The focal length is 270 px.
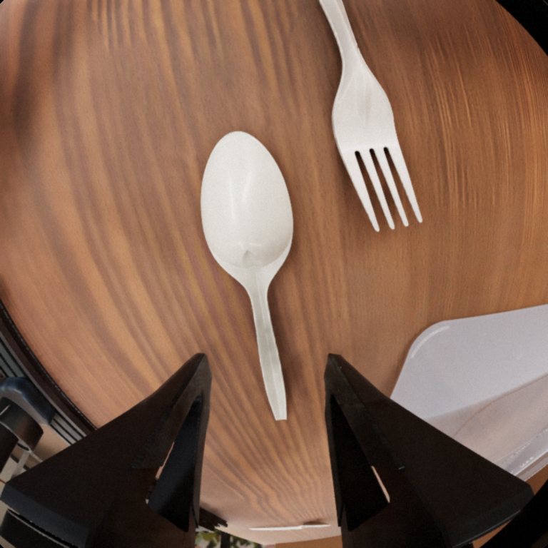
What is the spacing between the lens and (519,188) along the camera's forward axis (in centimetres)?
10.0

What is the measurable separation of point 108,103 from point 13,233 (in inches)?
3.86

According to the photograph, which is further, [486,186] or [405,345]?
[405,345]

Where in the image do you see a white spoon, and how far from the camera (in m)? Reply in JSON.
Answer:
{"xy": [253, 209], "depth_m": 0.092}

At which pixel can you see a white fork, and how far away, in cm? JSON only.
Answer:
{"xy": [359, 121], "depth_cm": 8.8}

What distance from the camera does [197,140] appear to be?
0.302ft

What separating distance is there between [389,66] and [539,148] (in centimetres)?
11.2

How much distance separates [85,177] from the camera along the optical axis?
0.307ft

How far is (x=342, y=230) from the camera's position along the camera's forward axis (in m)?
0.110

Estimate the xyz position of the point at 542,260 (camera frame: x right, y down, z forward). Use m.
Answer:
(0.194, -0.010, 0.121)

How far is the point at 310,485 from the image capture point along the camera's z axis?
0.767 ft

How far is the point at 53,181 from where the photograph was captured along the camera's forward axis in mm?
92

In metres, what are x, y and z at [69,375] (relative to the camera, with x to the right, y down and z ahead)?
(-0.154, 0.077, 0.148)

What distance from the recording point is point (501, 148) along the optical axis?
0.300ft

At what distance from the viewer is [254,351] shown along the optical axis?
13.7 cm

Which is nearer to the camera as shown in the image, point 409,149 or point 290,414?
point 409,149

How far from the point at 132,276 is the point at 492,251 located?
195 mm

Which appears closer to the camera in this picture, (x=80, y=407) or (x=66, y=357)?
(x=66, y=357)

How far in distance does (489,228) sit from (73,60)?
8.94 inches
